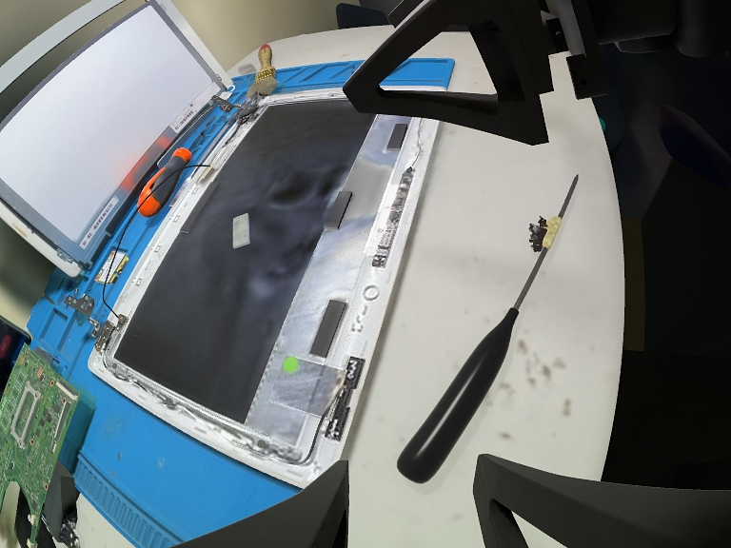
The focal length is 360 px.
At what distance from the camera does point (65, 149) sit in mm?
224

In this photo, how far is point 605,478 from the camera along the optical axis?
45.0cm

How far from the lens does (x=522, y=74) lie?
8.9 centimetres

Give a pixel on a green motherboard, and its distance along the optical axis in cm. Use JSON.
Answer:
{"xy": [39, 440], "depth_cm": 15.2}

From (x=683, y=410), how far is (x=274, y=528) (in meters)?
0.794

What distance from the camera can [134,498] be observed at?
5.72 inches

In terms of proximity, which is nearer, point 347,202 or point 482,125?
point 482,125

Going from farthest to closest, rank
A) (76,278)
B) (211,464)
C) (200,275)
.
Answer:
(76,278) → (200,275) → (211,464)

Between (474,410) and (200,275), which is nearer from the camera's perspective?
(474,410)

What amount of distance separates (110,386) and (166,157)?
0.236 meters

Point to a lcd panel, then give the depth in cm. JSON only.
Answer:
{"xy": [51, 169], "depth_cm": 21.5}

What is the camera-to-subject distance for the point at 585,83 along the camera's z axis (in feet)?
0.334

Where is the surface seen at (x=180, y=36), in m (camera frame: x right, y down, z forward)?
(-0.216, -0.277, 0.310)

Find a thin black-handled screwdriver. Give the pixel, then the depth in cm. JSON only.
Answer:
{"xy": [419, 458], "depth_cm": 12.5}

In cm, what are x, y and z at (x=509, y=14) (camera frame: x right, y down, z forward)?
(4.0, -7.2, 7.4)

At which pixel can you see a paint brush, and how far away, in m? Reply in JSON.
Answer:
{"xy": [265, 57], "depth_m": 0.386}

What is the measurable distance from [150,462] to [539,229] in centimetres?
25.4

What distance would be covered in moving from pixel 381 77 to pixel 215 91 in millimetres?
342

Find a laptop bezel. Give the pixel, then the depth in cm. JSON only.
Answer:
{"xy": [75, 22], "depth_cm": 20.3}

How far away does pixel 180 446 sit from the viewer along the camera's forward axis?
0.523 ft

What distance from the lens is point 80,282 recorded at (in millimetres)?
255

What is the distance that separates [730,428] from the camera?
39.6cm
